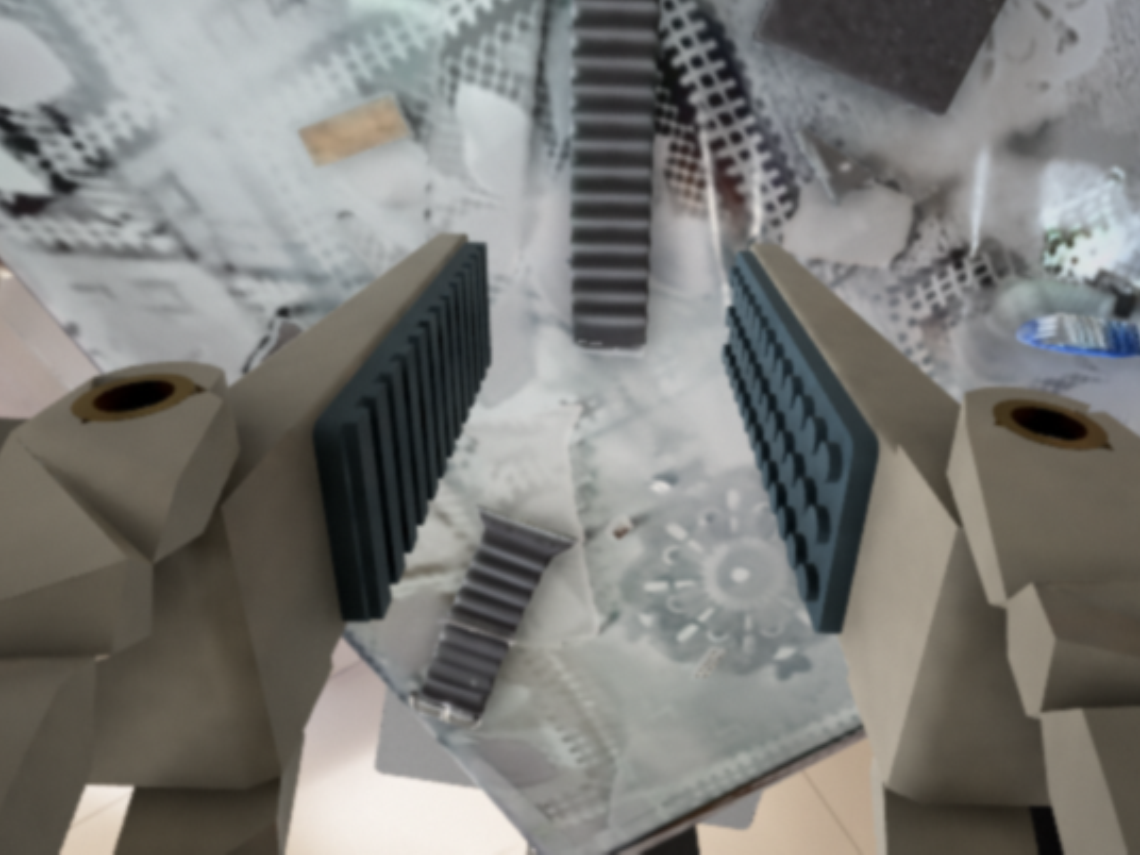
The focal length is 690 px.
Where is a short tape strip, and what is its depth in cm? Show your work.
Location: (339, 132)
Edges: (306, 149), (399, 114)
Span in pixels = sqrt((399 - 306)**2 + (149 - 114)**2) = 99 px
Actual span ~ 2.9 cm
Distance = focal length * actual span / span in pixels = 690 * 2.9 / 99 = 20.2 cm
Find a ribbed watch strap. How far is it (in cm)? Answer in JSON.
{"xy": [477, 654], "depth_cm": 23.7}
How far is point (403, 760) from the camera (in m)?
0.868
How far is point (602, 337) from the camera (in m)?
0.208
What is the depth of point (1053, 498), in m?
0.034
